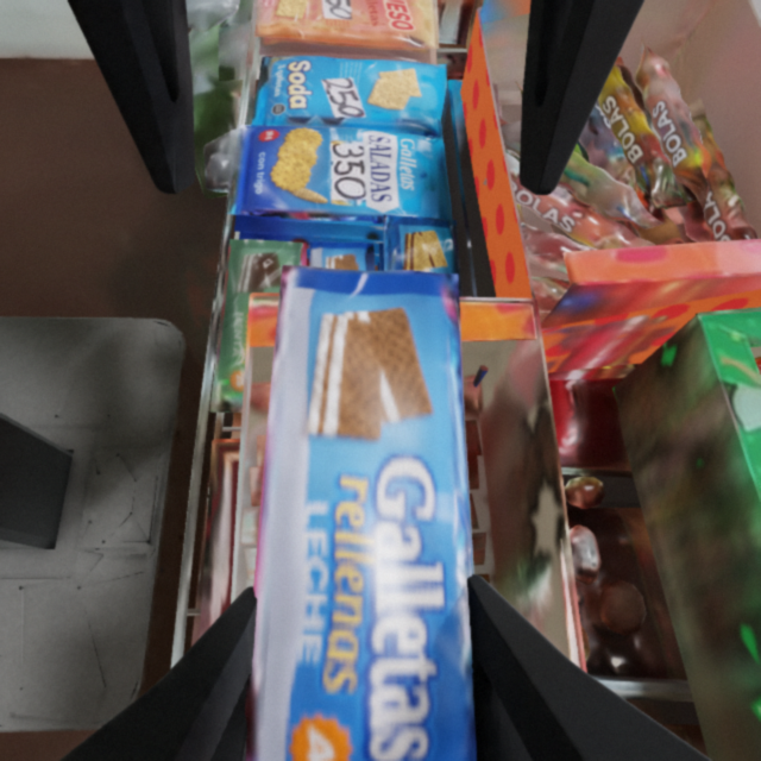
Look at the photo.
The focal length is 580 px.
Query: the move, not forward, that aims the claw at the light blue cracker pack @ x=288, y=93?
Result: 4.2 centimetres left, then 10.9 centimetres up.
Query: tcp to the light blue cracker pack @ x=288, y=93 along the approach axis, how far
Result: Approx. 31.6 centimetres.
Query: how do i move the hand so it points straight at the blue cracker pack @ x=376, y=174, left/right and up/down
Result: 1.1 centimetres right, then 6.4 centimetres up.
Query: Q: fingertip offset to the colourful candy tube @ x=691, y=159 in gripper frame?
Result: 15.2 centimetres right, then 7.4 centimetres up, then 19.1 centimetres forward.
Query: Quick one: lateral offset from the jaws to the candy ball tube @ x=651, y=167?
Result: 13.8 centimetres right.
